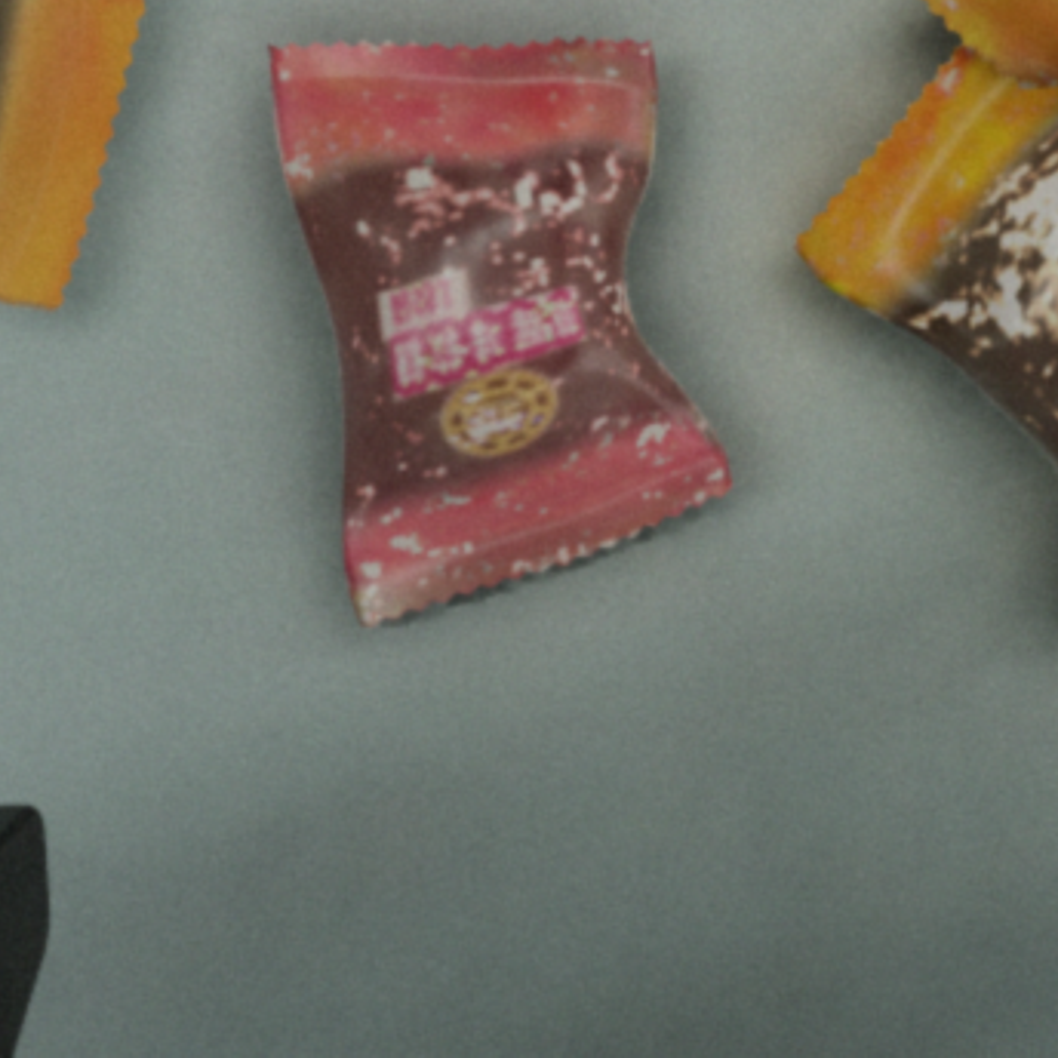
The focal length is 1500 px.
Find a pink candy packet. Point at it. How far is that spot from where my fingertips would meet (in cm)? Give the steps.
Where the fingertips would meet: at (649, 875), depth: about 10.7 cm
Pink candy packet: at (478, 352), depth: about 17.9 cm
Ahead = object depth - fingertip depth = 17.9 - 10.7 = 7.2 cm
Right of the fingertips: about -1.3 cm
Down from the fingertips: about -3.6 cm
Distance = sqrt(ahead^2 + right^2 + down^2) = sqrt(7.2^2 + (-1.3)^2 + (-3.6)^2) = 8.2 cm
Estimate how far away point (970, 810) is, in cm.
22.1
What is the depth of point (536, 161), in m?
0.18
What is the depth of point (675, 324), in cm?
21.0
